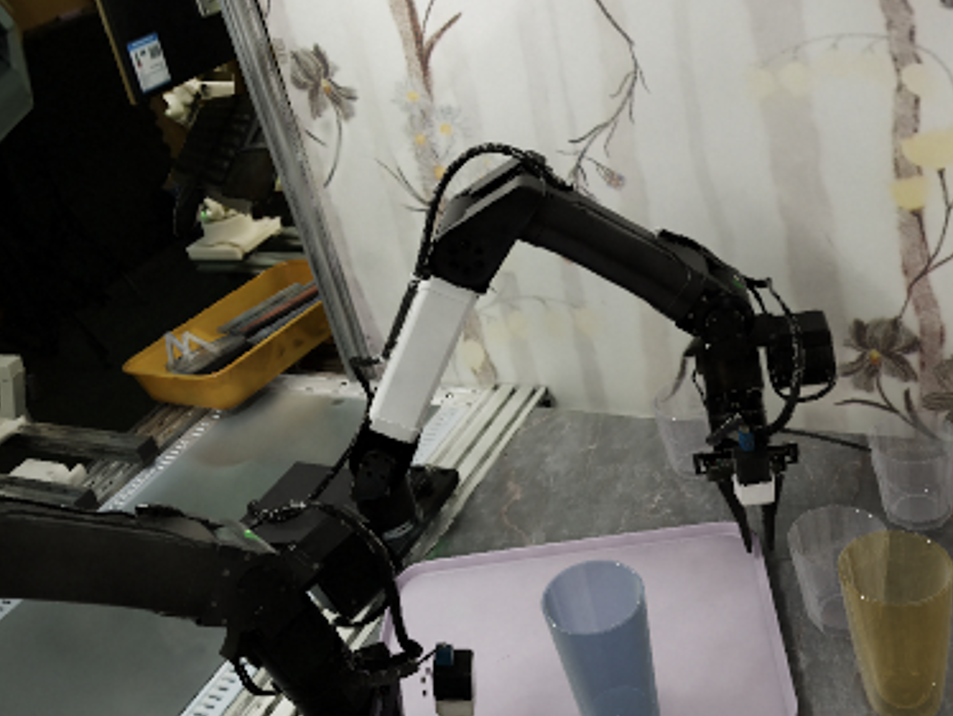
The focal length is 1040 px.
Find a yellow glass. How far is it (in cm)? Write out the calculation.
Position in the image: (908, 689)
Edges: (849, 626), (950, 626)
Size in the image = 950 - 849 = 101 px
True size ≈ 7.3 cm
Distance from the camera = focal length × true size / size in the image = 1040 × 7.3 / 101 = 75.2 cm
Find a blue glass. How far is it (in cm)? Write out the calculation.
Position in the image: (628, 709)
Edges: (560, 660), (651, 649)
Size in the image = √((651 - 560)² + (660 - 649)²) = 92 px
True size ≈ 7.3 cm
Distance from the camera = focal length × true size / size in the image = 1040 × 7.3 / 92 = 82.5 cm
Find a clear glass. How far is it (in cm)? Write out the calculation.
Position in the image: (908, 495)
Edges: (914, 413), (914, 529)
Size in the image = 529 - 413 = 116 px
True size ≈ 11.4 cm
Distance from the camera = focal length × true size / size in the image = 1040 × 11.4 / 116 = 102.2 cm
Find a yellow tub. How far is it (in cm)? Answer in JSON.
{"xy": [220, 383], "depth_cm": 147.6}
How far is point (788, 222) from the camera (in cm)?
114.1
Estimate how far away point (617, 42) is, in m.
1.124
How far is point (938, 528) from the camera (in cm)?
101.8
